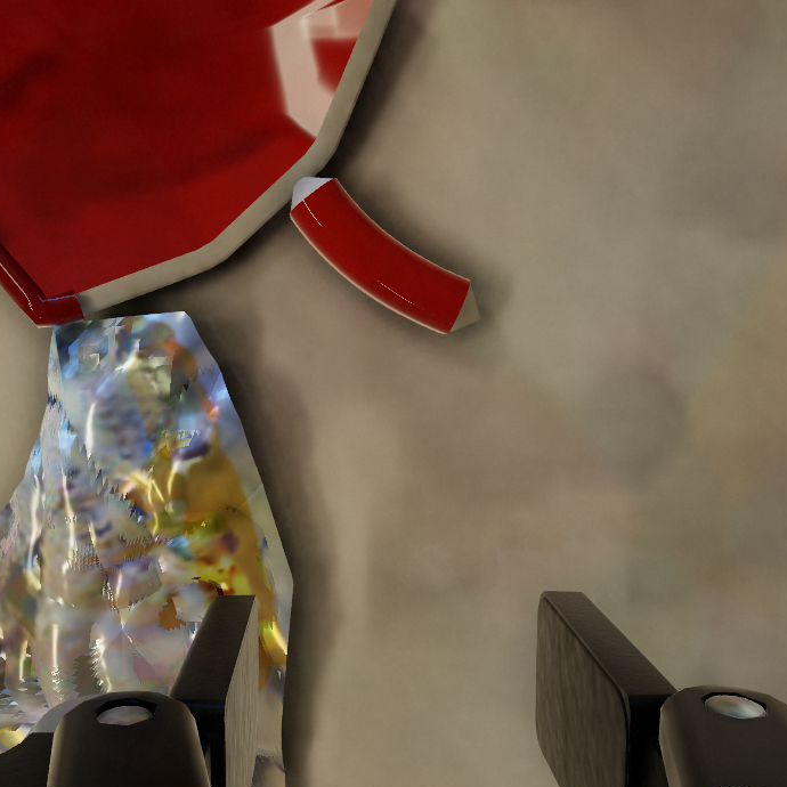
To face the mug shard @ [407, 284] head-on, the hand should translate 0.2 cm right and 5.3 cm up.
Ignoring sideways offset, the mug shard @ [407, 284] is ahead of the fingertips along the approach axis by 1.5 cm.
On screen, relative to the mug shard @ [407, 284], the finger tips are lower.
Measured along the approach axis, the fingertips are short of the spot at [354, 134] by 3.0 cm.
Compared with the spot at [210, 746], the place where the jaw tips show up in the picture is higher.
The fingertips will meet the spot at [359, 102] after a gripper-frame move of 0.5 cm left, 8.3 cm up and 3.0 cm forward.
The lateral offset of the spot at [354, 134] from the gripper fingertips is 0.6 cm left.
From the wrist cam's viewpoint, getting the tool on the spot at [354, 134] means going up.
